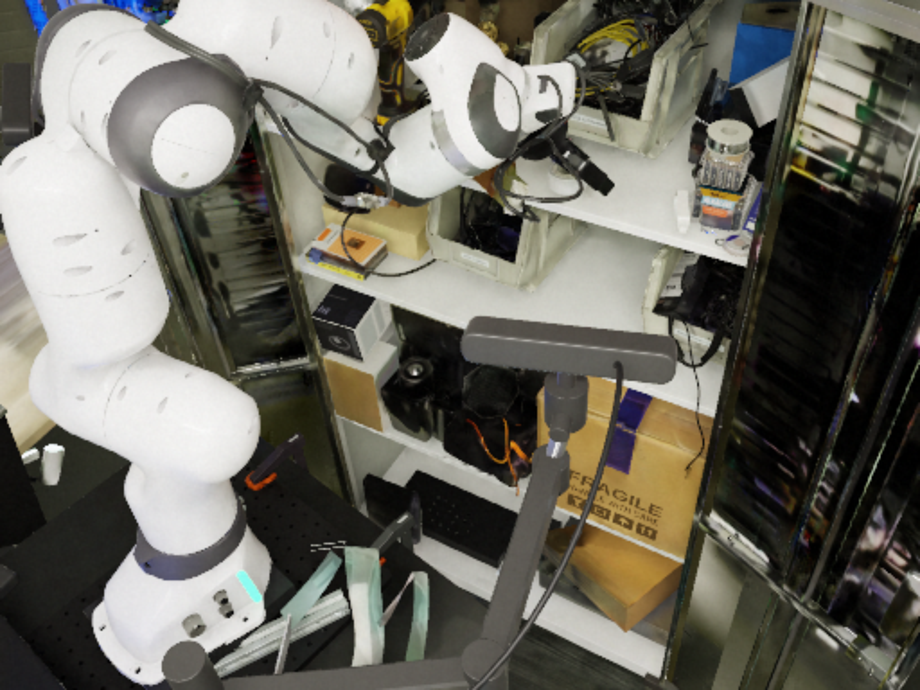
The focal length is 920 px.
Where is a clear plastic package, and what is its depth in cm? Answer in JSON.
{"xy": [714, 205], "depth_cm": 126.6}
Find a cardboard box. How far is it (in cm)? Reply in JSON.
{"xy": [351, 398], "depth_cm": 201.3}
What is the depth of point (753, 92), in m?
1.290
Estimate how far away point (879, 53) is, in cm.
94.1
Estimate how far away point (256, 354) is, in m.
1.904
